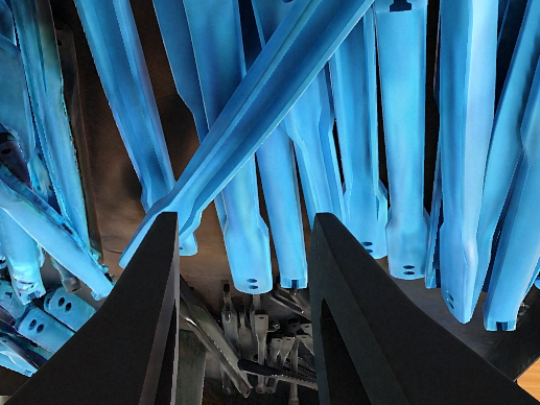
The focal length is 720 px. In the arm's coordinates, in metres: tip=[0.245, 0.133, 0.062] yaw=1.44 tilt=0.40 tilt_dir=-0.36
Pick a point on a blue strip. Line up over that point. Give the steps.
Blue strip: pixel (473, 39)
Spot straight below the gripper: (252, 145)
Offset right in the image ≈ 0.032 m
Offset up in the image ≈ 0.027 m
Image right, in the arm's axes = (cos(yaw), sin(yaw)) = (cos(1.44), sin(1.44)) = (0.130, 0.991)
Image up, in the arm's axes = (-sin(yaw), cos(yaw)) = (-0.991, 0.130)
Move = offset right · image right + offset up · image up = 0.032 · (0.130, 0.991) + 0.027 · (-0.991, 0.130) = (-0.023, 0.035) m
New position = tip + move = (0.245, 0.133) + (-0.023, 0.035) = (0.222, 0.168) m
Distance to move = √((-0.023)² + 0.035²) = 0.042 m
Lined up before the move (within 0.02 m)? 0.042 ≥ 0.02, so no
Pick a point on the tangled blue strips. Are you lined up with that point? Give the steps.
Tangled blue strips: pixel (33, 85)
Spot straight below the gripper: (252, 145)
Offset right in the image ≈ -0.040 m
Offset up in the image ≈ 0.009 m
Image right, in the arm's axes = (cos(yaw), sin(yaw)) = (cos(1.44), sin(1.44)) = (0.130, 0.991)
Image up, in the arm's axes = (-sin(yaw), cos(yaw)) = (-0.991, 0.130)
Move = offset right · image right + offset up · image up = -0.040 · (0.130, 0.991) + 0.009 · (-0.991, 0.130) = (-0.014, -0.038) m
New position = tip + move = (0.245, 0.133) + (-0.014, -0.038) = (0.231, 0.095) m
Distance to move = √((-0.014)² + (-0.038)²) = 0.040 m
Lined up (within 0.02 m)? 0.040 ≥ 0.02, so no
